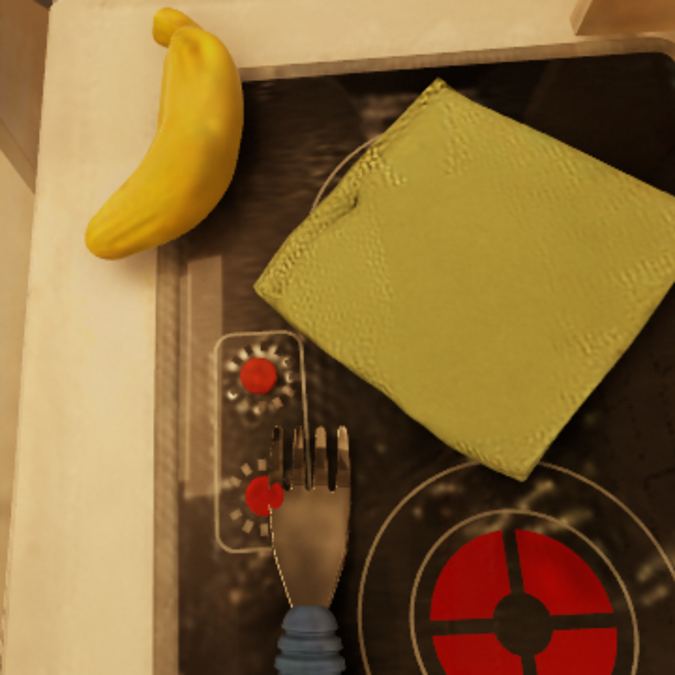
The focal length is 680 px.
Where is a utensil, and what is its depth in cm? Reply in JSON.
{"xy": [306, 518], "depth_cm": 19.8}
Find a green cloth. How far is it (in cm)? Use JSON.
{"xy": [484, 353], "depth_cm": 20.7}
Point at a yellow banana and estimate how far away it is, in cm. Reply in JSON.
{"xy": [212, 111], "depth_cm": 21.8}
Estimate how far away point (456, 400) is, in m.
0.203
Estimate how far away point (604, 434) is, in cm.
20.4
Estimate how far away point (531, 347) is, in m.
0.207
